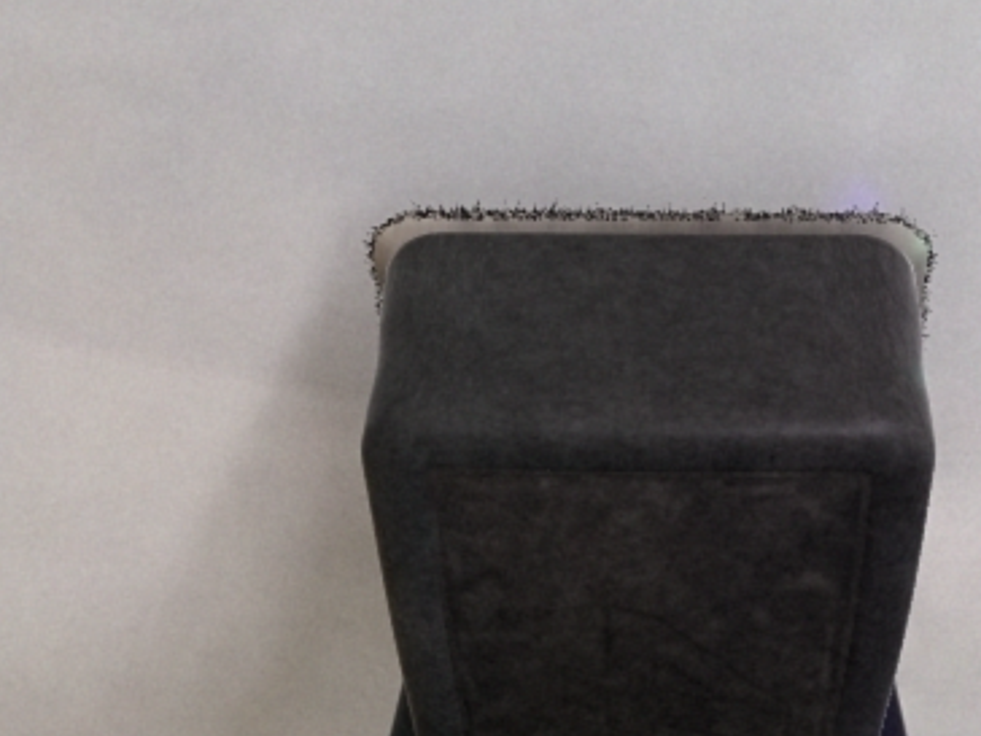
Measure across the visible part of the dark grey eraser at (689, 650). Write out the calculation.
Real size ~ 4.7 cm
Edges: (396, 646), (900, 653)
Size in the image = sqrt((900 - 396)**2 + (653 - 646)**2) = 504 px
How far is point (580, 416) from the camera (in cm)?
11.8
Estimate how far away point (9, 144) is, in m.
0.183
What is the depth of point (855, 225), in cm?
13.7
